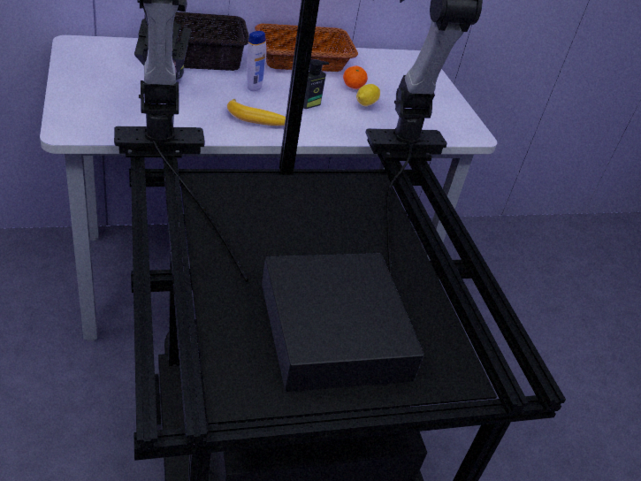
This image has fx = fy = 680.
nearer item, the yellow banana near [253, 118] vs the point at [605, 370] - The yellow banana near [253, 118]
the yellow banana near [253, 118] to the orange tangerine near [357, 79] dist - 0.39 metres
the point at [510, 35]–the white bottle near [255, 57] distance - 1.01 metres
